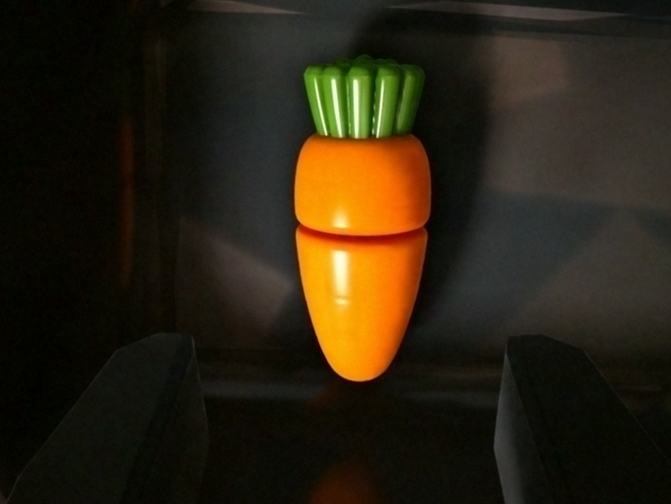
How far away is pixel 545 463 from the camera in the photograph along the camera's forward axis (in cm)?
8.9

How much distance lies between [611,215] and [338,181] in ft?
0.301

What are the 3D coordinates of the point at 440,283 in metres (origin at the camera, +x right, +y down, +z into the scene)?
(0.033, 0.010, 0.221)

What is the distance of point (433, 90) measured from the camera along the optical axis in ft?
0.680

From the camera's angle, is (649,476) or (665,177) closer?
(649,476)

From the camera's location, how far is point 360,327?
7.49 inches

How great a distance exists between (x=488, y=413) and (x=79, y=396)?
12.1 centimetres

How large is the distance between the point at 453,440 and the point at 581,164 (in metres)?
0.091

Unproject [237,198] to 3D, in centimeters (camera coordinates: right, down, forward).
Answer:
(-3.0, -1.6, 21.7)

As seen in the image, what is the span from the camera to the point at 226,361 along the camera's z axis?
8.98 inches

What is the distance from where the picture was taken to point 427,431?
0.709 feet

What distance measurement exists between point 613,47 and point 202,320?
0.149m

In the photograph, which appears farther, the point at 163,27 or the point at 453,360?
the point at 453,360

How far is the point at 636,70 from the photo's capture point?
0.670 feet

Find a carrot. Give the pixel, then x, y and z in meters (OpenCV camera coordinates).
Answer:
(355, 116), at (0.005, -0.034, 0.176)

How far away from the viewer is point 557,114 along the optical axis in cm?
20.8

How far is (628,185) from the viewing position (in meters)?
0.212

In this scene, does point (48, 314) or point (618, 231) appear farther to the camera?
point (618, 231)
